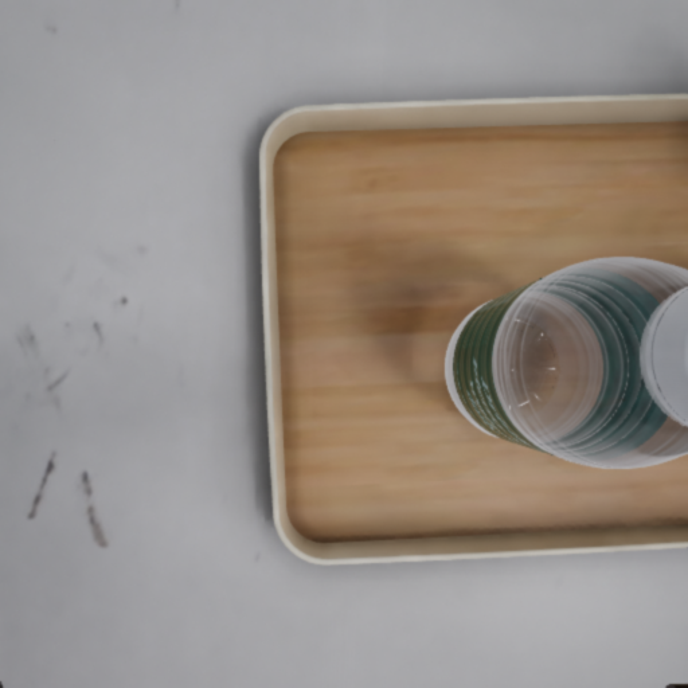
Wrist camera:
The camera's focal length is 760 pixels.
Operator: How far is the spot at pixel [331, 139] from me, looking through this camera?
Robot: 333 millimeters.
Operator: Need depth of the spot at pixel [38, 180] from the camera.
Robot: 332 millimeters.
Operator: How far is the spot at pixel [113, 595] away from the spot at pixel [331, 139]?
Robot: 218 millimeters.
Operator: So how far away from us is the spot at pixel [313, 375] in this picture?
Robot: 328 millimeters.
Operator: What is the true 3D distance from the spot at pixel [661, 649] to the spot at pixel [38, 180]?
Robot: 341 millimeters.
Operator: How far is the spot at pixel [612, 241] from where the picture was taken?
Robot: 337 millimeters.
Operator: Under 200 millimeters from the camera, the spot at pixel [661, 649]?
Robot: No.
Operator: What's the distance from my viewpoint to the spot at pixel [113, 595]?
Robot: 325 millimeters.
